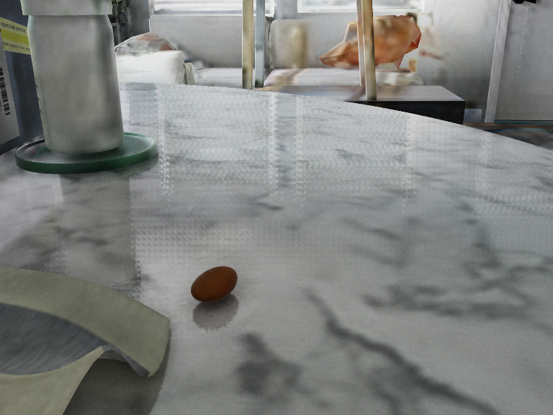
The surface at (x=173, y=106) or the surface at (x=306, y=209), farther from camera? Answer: The surface at (x=173, y=106).
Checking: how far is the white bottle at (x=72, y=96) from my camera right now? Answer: About 31.2 cm.
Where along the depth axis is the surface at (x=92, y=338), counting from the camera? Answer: About 14.0 cm.
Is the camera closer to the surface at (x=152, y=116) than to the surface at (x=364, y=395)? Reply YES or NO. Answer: NO.
